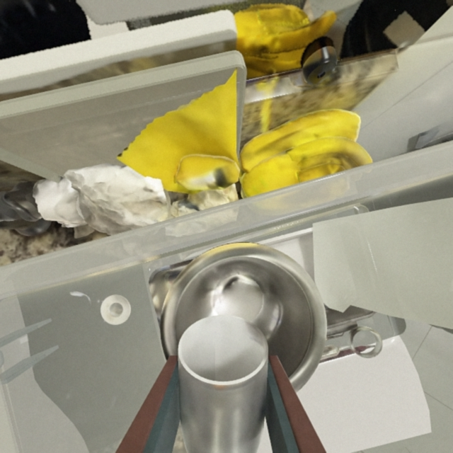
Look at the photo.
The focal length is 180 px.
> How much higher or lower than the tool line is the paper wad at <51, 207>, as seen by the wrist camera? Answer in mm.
up 92 millimeters
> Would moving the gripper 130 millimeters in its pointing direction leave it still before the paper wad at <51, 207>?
no
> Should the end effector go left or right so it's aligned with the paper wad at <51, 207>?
left
